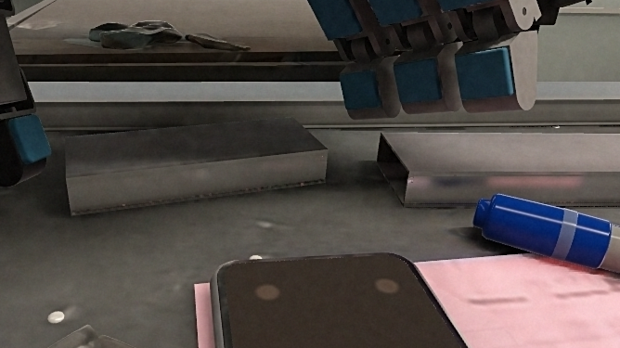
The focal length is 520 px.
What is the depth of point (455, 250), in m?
0.220
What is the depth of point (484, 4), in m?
0.202
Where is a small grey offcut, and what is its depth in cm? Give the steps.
Position in the image: (158, 177)
Endpoints: (66, 176), (322, 144)
Apparent size = √((322 - 66)² + (176 - 144)²) = 258 px
Real size ≈ 12.3 cm
Distance from the camera = focal length × real size / apparent size = 520 × 12.3 / 258 = 24.8 cm
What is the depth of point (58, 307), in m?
0.181
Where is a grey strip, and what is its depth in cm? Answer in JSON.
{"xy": [587, 159], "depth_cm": 26.0}
